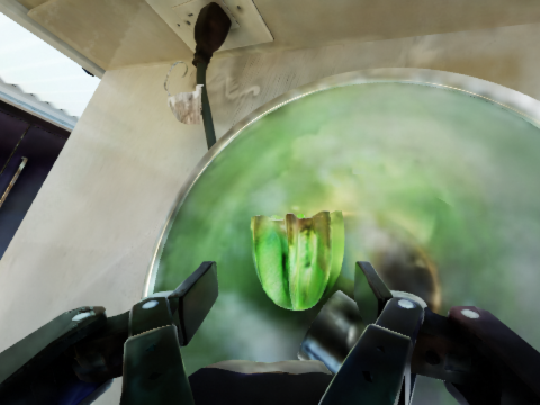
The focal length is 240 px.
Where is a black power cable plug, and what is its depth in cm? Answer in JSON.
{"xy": [210, 25], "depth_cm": 22.2}
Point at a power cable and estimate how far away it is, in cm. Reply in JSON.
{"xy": [200, 69], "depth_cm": 22.3}
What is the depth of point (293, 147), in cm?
15.6
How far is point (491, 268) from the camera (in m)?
0.118
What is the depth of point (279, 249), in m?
0.139
